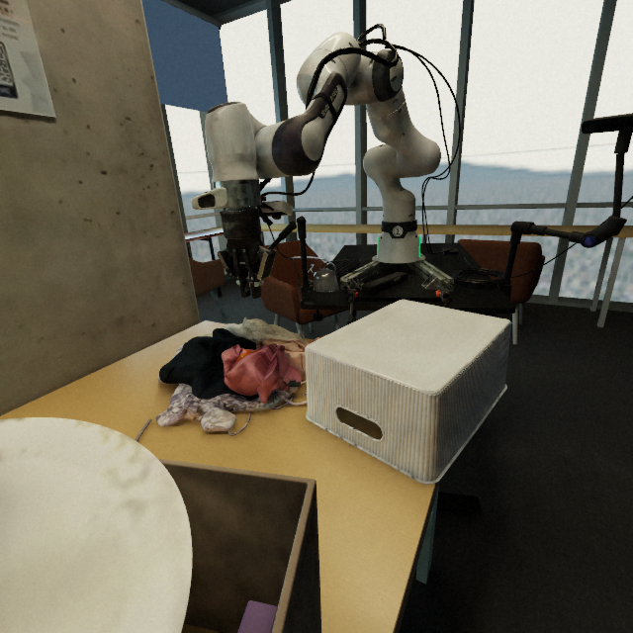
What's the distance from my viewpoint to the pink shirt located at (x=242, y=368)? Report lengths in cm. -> 72.7 cm.
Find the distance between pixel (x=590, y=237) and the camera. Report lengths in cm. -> 87.7 cm.
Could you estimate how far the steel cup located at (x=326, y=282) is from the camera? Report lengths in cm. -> 115.7 cm.
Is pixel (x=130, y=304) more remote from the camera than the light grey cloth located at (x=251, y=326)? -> Yes.
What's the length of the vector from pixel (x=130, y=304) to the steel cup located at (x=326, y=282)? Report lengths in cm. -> 60.1 cm.
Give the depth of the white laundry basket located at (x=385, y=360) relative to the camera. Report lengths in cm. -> 62.2 cm.
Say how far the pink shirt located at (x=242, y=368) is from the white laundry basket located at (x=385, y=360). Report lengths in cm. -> 29.5 cm.
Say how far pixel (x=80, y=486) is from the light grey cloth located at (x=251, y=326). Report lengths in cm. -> 65.8 cm.
